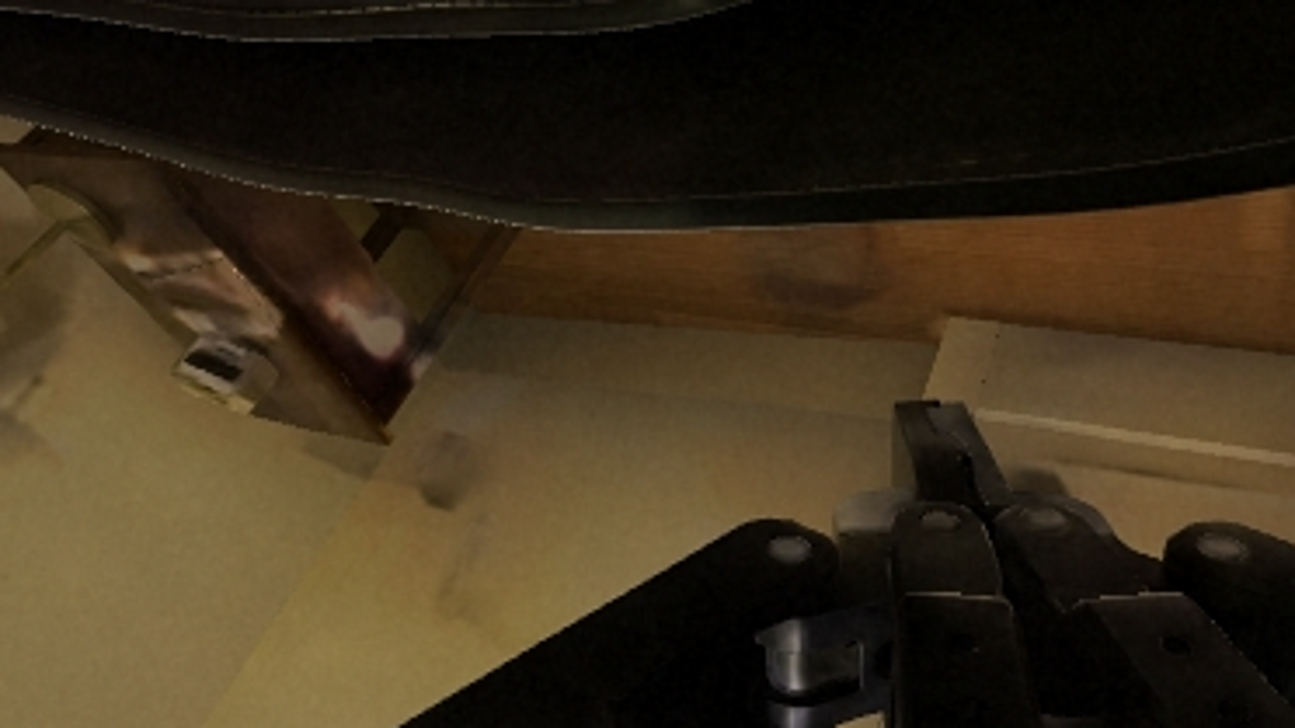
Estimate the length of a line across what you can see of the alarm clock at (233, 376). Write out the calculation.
True size ~ 13.8 cm
Endpoints: (181, 355), (266, 389)
Size in pixels = sqrt((266 - 181)**2 + (389 - 355)**2) = 92 px
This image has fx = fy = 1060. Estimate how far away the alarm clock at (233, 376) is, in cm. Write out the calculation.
Distance from the camera = focal length * true size / size in pixels = 1060 * 13.8 / 92 = 159.0 cm
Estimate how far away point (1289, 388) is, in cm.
161.6
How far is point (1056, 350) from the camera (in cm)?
178.6
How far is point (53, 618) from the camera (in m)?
1.731
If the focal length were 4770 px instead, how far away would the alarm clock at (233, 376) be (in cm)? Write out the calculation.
Distance from the camera = focal length * true size / size in pixels = 4770 * 13.8 / 92 = 715.5 cm
